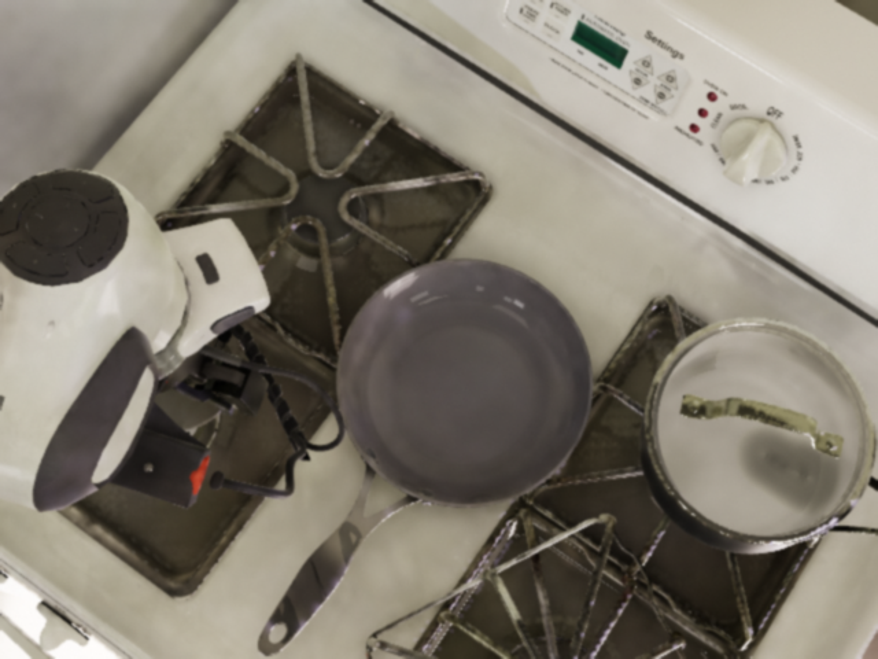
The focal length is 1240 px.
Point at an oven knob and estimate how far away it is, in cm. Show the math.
Pixel: (746, 159)
Opposite edges: (721, 152), (787, 149)
Apparent span = sqrt((787 - 721)^2 + (152 - 149)^2) = 66 px
Physical span: about 4.9 cm
Depth = focal length * physical span / apparent span = 1240 * 4.9 / 66 = 92.1 cm
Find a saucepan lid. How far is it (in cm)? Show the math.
Pixel: (748, 466)
Opposite edges: (644, 430), (873, 430)
Apparent span = 873 - 644 = 229 px
Physical span: about 16.9 cm
Depth = focal length * physical span / apparent span = 1240 * 16.9 / 229 = 91.5 cm
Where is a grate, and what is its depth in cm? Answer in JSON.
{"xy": [630, 588], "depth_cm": 96.9}
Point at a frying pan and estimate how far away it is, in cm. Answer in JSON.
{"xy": [475, 359], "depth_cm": 105.1}
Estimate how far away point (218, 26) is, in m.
1.131
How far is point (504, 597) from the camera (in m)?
0.928
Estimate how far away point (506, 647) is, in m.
1.001
